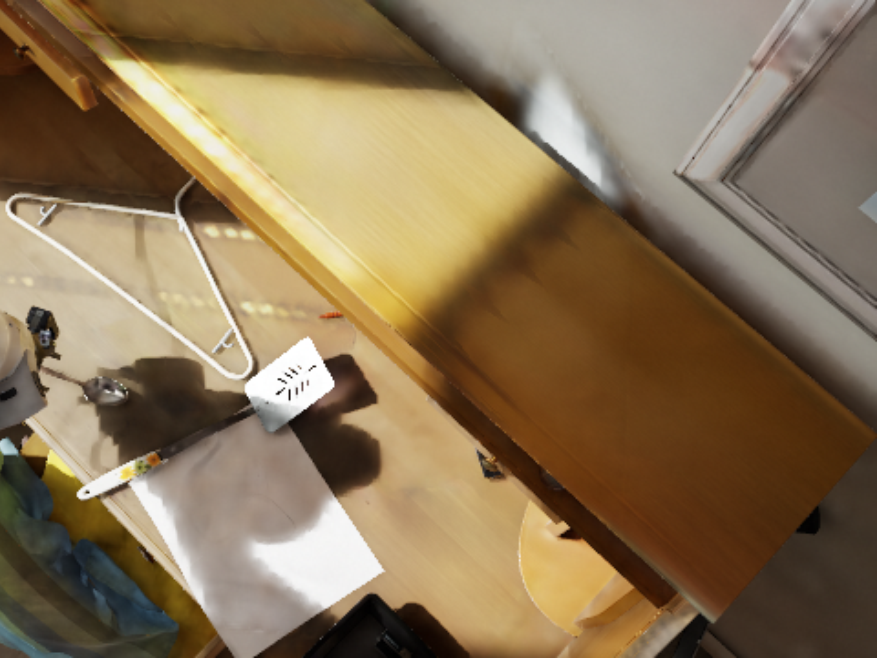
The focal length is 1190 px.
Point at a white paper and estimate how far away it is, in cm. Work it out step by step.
Pixel: (265, 505)
Edge pixels: (197, 443), (311, 617)
Span in pixels = √((311 - 197)² + (617 - 443)²) = 208 px
Real span ≈ 26.6 cm
Distance from the camera = focal length · real span / span in pixels = 1190 · 26.6 / 208 = 152.2 cm
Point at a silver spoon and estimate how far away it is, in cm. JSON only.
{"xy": [92, 388], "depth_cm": 157.4}
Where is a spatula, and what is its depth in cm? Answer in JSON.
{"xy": [278, 404], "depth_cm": 154.6}
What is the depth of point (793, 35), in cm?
81.9
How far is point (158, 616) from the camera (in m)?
1.750
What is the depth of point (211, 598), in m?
1.492
